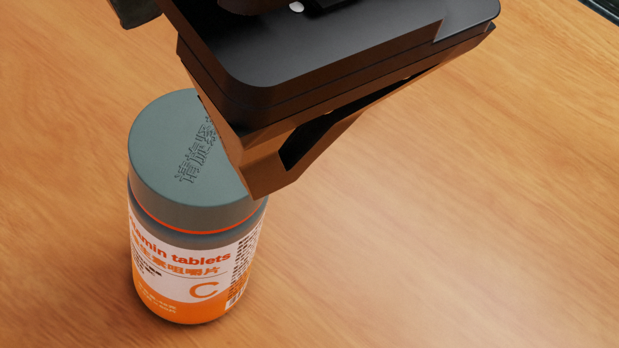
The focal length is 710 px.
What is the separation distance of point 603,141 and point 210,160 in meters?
0.28

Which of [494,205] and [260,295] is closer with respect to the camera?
[260,295]

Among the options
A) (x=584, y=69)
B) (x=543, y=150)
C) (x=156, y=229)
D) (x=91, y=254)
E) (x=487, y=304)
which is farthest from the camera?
(x=584, y=69)

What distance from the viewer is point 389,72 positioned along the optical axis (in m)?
0.14

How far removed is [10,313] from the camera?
1.001 ft

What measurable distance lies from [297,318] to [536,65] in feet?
0.77

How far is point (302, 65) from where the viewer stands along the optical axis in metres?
0.12

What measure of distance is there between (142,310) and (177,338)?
0.02 m

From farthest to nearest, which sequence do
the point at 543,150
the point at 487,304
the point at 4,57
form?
the point at 543,150, the point at 4,57, the point at 487,304

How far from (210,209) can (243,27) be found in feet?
0.40

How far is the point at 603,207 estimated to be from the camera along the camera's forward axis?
396 mm

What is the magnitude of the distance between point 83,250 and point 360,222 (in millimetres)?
136

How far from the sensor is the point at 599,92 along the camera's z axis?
0.45 meters

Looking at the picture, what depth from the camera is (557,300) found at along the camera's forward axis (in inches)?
14.07

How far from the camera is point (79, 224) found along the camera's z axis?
1.093 feet

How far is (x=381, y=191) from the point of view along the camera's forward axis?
375 mm

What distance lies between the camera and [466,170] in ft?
1.29

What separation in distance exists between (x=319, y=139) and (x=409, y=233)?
0.642 ft

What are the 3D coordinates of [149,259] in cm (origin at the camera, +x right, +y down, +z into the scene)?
(-6.2, 3.3, 27.2)

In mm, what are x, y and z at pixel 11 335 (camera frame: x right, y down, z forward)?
(-127, 68, 300)

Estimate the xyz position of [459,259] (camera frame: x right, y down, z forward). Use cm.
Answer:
(7.7, 4.4, 36.0)

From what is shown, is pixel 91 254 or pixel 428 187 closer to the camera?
pixel 91 254

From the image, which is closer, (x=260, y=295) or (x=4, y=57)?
(x=260, y=295)
